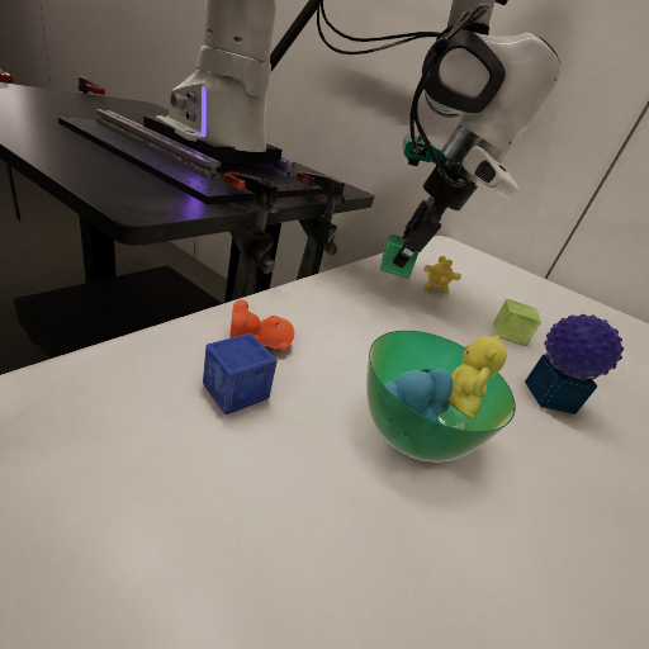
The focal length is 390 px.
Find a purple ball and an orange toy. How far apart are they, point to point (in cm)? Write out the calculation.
Purple ball: at (582, 353), depth: about 47.2 cm
Orange toy: at (241, 317), depth: about 45.7 cm
Gap in the image plane: about 41.5 cm
Depth gap = 47.2 - 45.7 = 1.5 cm
Total distance = sqrt(gap in the image plane^2 + depth gap^2) = sqrt(41.5^2 + 1.5^2) = 41.5 cm
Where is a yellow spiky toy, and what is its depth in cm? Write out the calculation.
Pixel: (440, 276)
Opposite edges: (425, 287), (452, 268)
Span in the image = sqrt((452 - 425)^2 + (287 - 268)^2) = 33 px
Real span: about 6.2 cm
Depth = focal length * real span / span in the image = 390 * 6.2 / 33 = 73.3 cm
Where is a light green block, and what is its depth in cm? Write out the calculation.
Pixel: (512, 314)
Opposite edges: (498, 313), (534, 331)
Span in the image = sqrt((534 - 498)^2 + (331 - 313)^2) = 40 px
Real span: about 7.0 cm
Depth = focal length * real span / span in the image = 390 * 7.0 / 40 = 68.2 cm
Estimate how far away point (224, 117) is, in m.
0.659
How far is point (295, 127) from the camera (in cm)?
139.0
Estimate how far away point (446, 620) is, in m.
0.279
